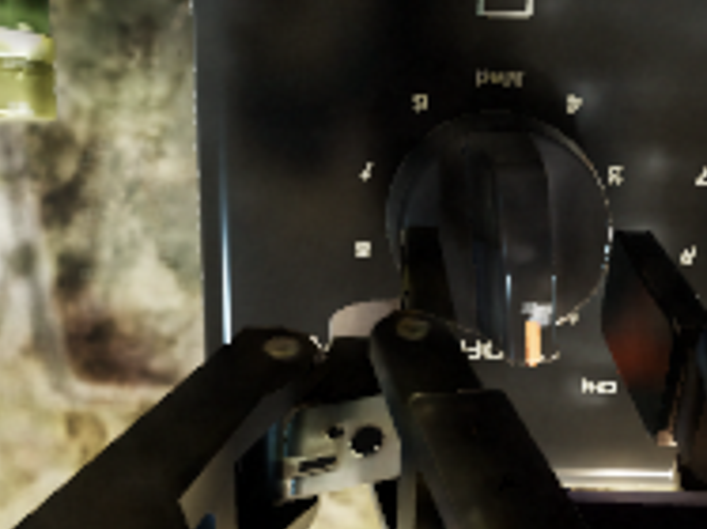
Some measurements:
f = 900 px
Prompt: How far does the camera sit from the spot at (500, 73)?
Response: 18.8 cm

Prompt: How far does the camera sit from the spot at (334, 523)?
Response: 30.6 cm

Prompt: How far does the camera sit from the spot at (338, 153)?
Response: 19.4 cm

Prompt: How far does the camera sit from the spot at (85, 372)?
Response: 29.9 cm

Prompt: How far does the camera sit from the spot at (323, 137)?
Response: 19.3 cm

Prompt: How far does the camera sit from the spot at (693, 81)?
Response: 19.0 cm

